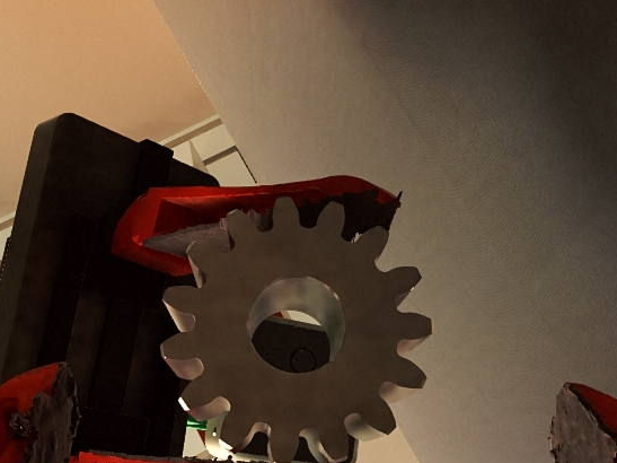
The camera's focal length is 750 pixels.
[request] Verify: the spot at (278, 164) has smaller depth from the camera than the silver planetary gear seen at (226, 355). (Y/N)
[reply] N
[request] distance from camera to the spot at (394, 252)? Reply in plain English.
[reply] That's 49.8 cm.
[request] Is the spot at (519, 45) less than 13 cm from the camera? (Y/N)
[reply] N
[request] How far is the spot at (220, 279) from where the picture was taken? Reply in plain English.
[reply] Somewhere near 11.6 cm.
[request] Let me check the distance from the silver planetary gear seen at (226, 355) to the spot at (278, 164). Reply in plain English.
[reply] Close to 59.0 cm.
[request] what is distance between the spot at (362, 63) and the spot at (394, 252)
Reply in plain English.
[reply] Approximately 14.8 cm.
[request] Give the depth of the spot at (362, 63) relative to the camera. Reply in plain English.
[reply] The spot at (362, 63) sits about 39.5 cm away.
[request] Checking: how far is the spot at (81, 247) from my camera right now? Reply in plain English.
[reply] It's 17.2 cm away.
